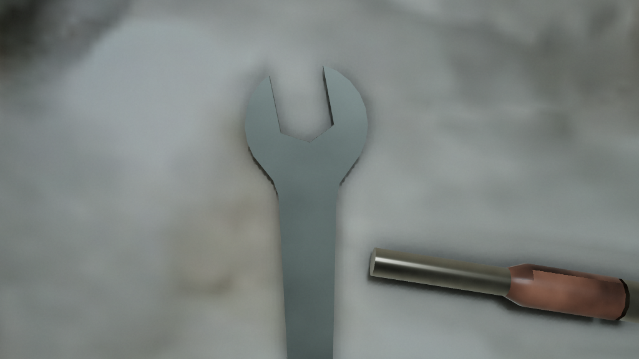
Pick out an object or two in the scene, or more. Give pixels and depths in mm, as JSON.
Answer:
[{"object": "small grey wrench", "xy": [296, 163], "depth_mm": 110}]

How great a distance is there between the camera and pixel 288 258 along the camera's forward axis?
11.3 cm

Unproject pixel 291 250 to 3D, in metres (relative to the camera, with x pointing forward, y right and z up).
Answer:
(0.112, -0.006, -0.015)

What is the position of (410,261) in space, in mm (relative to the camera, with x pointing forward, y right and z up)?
(109, 18, -17)

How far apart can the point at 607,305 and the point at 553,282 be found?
12mm

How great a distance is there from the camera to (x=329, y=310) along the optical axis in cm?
11.4

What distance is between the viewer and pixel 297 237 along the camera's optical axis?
0.11 metres

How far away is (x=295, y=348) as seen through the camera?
0.378 feet

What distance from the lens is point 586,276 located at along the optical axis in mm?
110

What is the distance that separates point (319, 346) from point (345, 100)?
5.3 centimetres

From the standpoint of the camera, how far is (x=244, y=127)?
10.9cm

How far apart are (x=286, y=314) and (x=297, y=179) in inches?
1.14

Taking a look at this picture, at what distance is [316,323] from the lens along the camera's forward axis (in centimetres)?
11.5

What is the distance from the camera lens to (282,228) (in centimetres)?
11.2
